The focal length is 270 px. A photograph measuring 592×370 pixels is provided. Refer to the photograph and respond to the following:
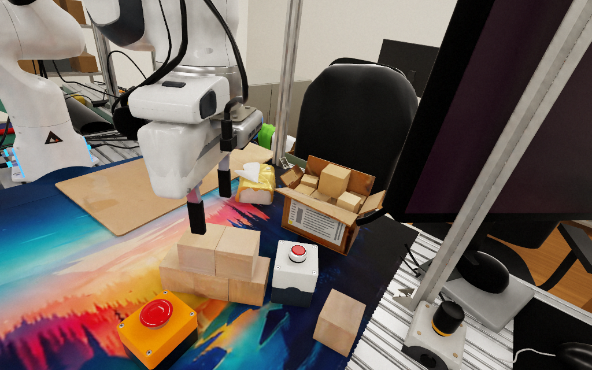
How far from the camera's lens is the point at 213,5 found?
0.19 meters

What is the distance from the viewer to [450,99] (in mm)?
322

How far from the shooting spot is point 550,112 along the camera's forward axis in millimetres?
366

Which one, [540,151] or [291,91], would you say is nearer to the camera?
[540,151]

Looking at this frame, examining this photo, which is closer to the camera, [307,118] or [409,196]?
[409,196]

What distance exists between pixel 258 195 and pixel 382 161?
0.77m

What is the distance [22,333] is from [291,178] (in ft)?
1.64

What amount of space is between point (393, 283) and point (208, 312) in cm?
35.8

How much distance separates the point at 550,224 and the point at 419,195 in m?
1.08

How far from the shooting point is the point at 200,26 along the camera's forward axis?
251 mm

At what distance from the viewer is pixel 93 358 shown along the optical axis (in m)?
0.37

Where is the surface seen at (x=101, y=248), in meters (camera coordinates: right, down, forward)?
(-0.380, 0.125, 0.533)

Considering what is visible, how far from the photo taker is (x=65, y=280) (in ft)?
1.52

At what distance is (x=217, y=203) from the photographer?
0.71m

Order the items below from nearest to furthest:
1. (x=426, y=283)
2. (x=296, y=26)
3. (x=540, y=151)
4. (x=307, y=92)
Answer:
(x=540, y=151), (x=426, y=283), (x=296, y=26), (x=307, y=92)

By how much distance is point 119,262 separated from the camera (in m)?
0.51

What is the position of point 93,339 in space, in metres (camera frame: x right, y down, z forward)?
(-0.291, 0.222, 0.392)

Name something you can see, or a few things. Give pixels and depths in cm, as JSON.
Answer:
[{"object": "wooden block", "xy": [170, 272], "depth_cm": 44.9}, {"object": "brown cardboard box", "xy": [313, 222], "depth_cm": 60.5}, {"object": "orange button box", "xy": [157, 322], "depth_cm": 34.5}]
